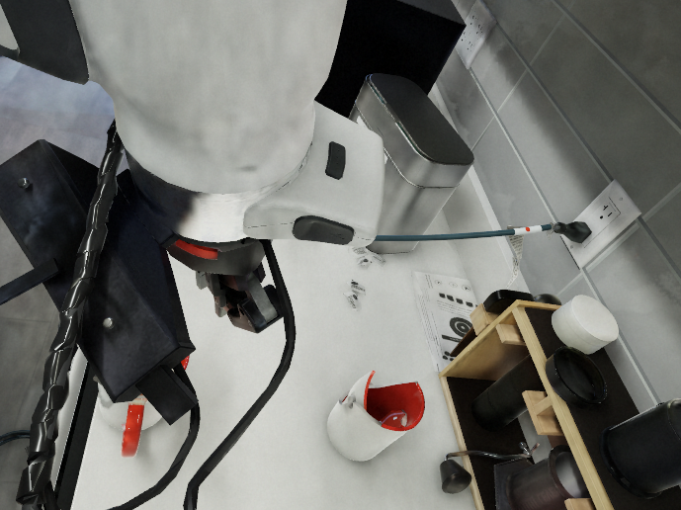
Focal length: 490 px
What's the camera's distance to the round black lid at (x=568, y=378)?
1. 95 cm
2. 57 cm
3. 35 cm
=> 2
Guess how far the black container at (x=677, y=431) is from the lens.
1. 102 cm
2. 223 cm
3. 47 cm
4. 21 cm
=> 3
Find the distance between the round black lid at (x=568, y=378) and the spot at pixel (x=236, y=462).
1. 39 cm
2. 58 cm
=> 1
